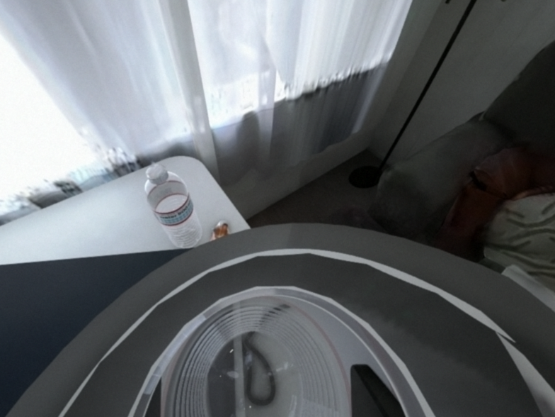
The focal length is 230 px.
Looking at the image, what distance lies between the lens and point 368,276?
0.018 metres

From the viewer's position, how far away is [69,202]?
1.584ft

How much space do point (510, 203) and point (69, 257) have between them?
118.8cm

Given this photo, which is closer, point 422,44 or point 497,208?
point 497,208

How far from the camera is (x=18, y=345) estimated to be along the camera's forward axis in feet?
0.597

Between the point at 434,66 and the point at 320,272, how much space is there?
160.0 cm

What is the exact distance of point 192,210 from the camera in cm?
38.4

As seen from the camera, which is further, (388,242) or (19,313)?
(19,313)

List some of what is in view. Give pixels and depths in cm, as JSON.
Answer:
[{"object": "water bottle", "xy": [173, 206], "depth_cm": 33.4}]

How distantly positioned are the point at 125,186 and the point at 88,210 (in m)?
0.091

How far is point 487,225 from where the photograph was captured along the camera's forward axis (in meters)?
0.833

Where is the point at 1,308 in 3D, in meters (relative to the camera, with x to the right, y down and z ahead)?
(-0.249, 0.088, 0.193)

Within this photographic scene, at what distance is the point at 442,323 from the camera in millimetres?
16

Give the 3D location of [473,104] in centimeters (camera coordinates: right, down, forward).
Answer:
(91.8, -51.3, 118.2)

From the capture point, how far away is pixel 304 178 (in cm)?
146.1

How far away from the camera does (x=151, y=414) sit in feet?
0.205

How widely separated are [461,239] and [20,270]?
1.044 metres

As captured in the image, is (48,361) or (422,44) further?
(422,44)
